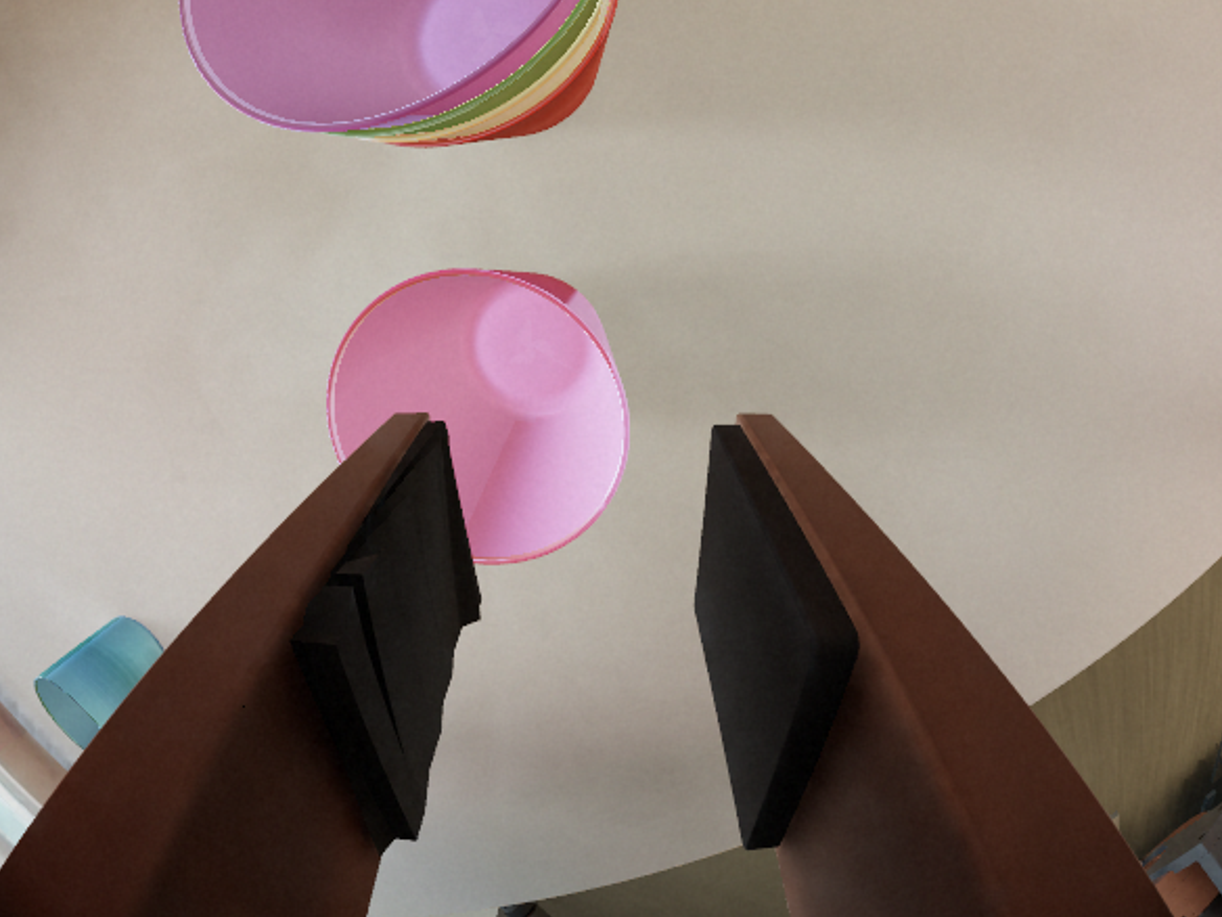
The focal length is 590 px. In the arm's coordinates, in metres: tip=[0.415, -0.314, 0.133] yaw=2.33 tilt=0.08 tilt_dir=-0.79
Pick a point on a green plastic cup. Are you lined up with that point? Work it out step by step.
Green plastic cup: at (576, 19)
Going straight down, the gripper lands at: (612, 369)
Error right in the picture ≈ -0.005 m
Error up in the picture ≈ 0.067 m
Picture right, in the arm's axes = (cos(yaw), sin(yaw)) = (cos(2.33), sin(2.33)) = (-0.688, 0.725)
Picture up, in the arm's axes = (-sin(yaw), cos(yaw)) = (-0.725, -0.688)
Move = error right × picture right + error up × picture up = -0.005 × (-0.688, 0.725) + 0.067 × (-0.725, -0.688) = (-0.045, -0.050) m
Target = tip + move = (0.415, -0.314) + (-0.045, -0.050) = (0.370, -0.364) m
Distance to move = √((-0.045)² + (-0.050)²) = 0.067 m
Lined up (within 0.02 m)? 0.067 ≥ 0.02, so no
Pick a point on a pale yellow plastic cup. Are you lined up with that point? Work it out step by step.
Pale yellow plastic cup: at (505, 109)
Going straight down, the gripper lands at: (612, 369)
Error right in the picture ≈ -0.019 m
Error up in the picture ≈ 0.054 m
Picture right, in the arm's axes = (cos(yaw), sin(yaw)) = (cos(2.33), sin(2.33)) = (-0.688, 0.725)
Picture up, in the arm's axes = (-sin(yaw), cos(yaw)) = (-0.725, -0.688)
Move = error right × picture right + error up × picture up = -0.019 × (-0.688, 0.725) + 0.054 × (-0.725, -0.688) = (-0.026, -0.051) m
Target = tip + move = (0.415, -0.314) + (-0.026, -0.051) = (0.389, -0.365) m
Distance to move = √((-0.026)² + (-0.051)²) = 0.057 m
Lined up (within 0.02 m)? 0.057 ≥ 0.02, so no
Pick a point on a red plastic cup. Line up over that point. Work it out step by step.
Red plastic cup: at (519, 120)
Going straight down, the gripper lands at: (612, 369)
Error right in the picture ≈ -0.019 m
Error up in the picture ≈ 0.054 m
Picture right, in the arm's axes = (cos(yaw), sin(yaw)) = (cos(2.33), sin(2.33)) = (-0.688, 0.725)
Picture up, in the arm's axes = (-sin(yaw), cos(yaw)) = (-0.725, -0.688)
Move = error right × picture right + error up × picture up = -0.019 × (-0.688, 0.725) + 0.054 × (-0.725, -0.688) = (-0.026, -0.051) m
Target = tip + move = (0.415, -0.314) + (-0.026, -0.051) = (0.389, -0.365) m
Distance to move = √((-0.026)² + (-0.051)²) = 0.057 m
Lined up before the move (within 0.02 m)? 0.057 ≥ 0.02, so no
